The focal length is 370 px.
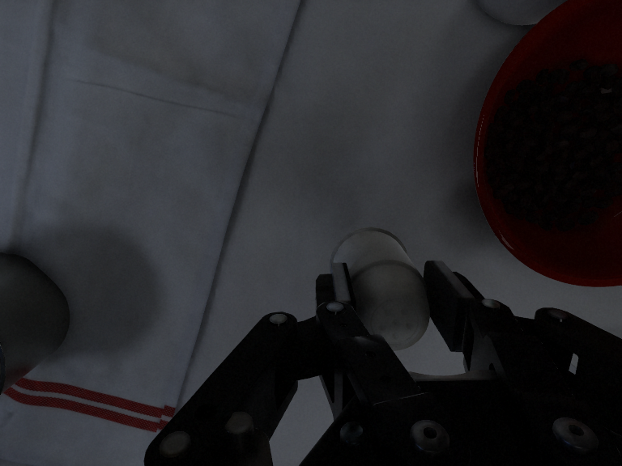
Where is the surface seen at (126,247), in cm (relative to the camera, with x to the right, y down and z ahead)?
(-13.4, 1.1, 27.2)

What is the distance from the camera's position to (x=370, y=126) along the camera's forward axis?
9.96 inches

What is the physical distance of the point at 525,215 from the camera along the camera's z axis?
25.2 cm

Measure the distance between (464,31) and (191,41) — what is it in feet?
0.577

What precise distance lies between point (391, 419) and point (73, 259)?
273mm

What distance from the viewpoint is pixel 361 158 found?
0.258 metres

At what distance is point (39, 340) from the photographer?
0.247 m

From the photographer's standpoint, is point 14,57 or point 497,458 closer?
point 497,458

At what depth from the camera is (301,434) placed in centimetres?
30.9

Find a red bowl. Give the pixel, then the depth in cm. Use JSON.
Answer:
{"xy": [558, 251], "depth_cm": 23.8}

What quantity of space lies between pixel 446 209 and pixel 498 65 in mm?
99

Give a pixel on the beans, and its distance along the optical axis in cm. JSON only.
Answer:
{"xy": [599, 181], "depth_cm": 25.1}

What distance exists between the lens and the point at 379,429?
2.83 inches

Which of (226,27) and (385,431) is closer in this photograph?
(385,431)

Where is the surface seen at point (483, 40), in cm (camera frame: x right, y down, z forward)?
(11.2, -12.5, 24.0)

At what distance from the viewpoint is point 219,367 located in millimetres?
95

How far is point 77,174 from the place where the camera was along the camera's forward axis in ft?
0.819

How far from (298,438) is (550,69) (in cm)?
32.6

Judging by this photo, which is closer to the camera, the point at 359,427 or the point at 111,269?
the point at 359,427
